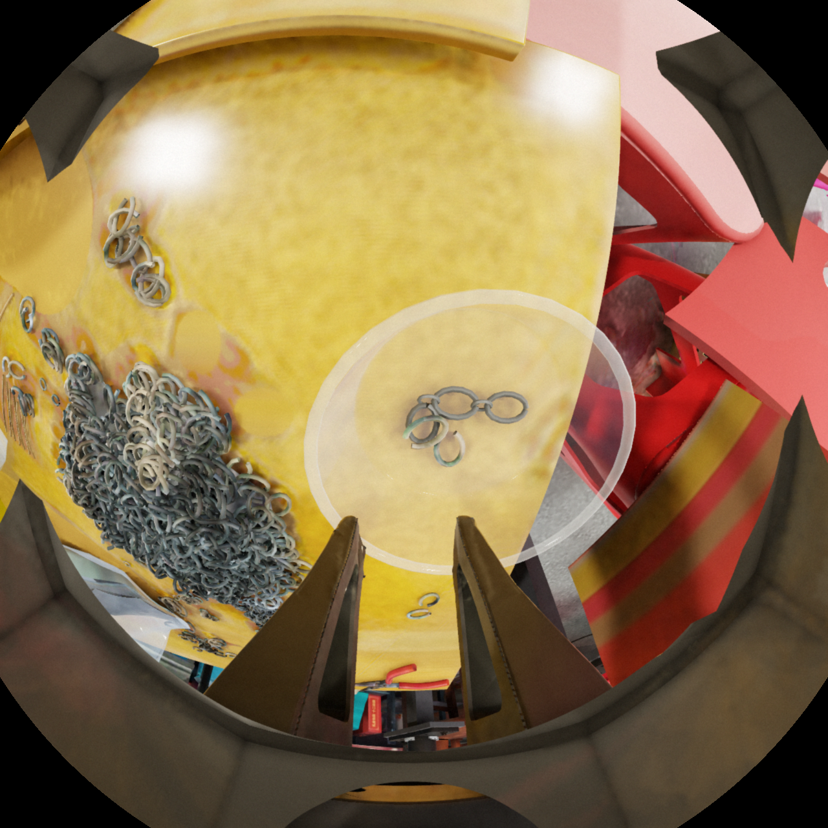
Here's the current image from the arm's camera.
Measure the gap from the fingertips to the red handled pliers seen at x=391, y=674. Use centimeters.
Approx. 31.1 cm.
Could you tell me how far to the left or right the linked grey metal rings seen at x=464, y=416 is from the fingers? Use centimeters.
Right: 2.3 cm.
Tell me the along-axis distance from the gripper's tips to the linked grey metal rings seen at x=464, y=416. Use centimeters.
Approx. 4.8 cm.
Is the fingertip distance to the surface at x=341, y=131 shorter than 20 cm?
Yep.
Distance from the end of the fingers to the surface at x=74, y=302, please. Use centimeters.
Approx. 19.7 cm.
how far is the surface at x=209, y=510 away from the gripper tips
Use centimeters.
Approx. 11.5 cm.
